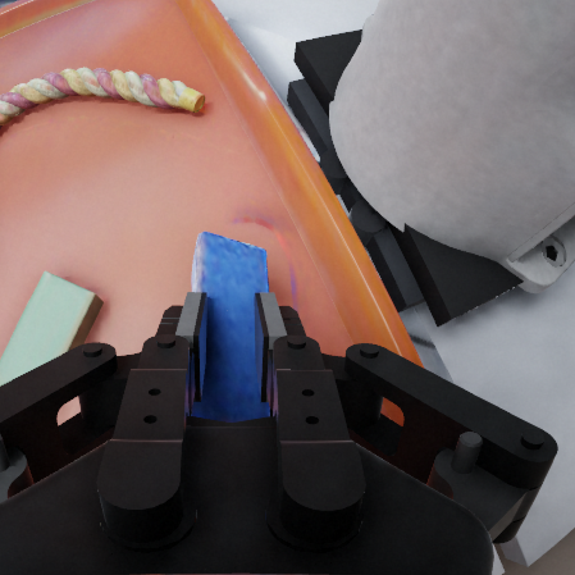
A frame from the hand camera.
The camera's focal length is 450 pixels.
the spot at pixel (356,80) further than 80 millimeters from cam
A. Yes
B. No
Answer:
A
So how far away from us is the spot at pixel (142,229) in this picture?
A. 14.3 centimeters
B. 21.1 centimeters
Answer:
B
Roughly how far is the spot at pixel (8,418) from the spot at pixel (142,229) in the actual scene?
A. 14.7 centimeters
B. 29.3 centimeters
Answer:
A
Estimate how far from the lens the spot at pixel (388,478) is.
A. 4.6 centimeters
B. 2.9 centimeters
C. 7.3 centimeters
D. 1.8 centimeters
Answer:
C
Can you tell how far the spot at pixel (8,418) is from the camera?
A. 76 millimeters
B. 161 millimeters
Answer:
A
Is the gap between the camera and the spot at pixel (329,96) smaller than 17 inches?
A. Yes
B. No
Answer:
A
